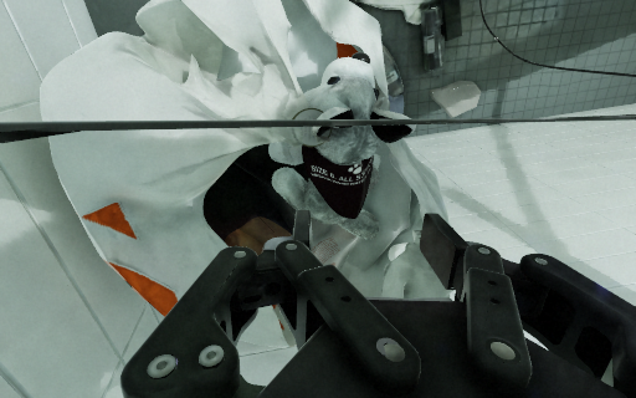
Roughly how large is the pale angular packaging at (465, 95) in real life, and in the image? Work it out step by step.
Actual size ≈ 18.3 cm
Endpoints: (439, 104), (480, 91)
Apparent size = √((480 − 439)² + (104 − 91)²) = 43 px
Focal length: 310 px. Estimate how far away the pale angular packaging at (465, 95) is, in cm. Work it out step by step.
Distance from the camera = focal length × actual size / apparent size = 310 × 18.3 / 43 = 131.9 cm
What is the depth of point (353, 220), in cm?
29.2
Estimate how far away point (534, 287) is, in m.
0.112
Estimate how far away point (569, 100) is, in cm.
141.3
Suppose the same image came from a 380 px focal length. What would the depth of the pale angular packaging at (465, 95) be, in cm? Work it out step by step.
Distance from the camera = focal length × actual size / apparent size = 380 × 18.3 / 43 = 161.7 cm
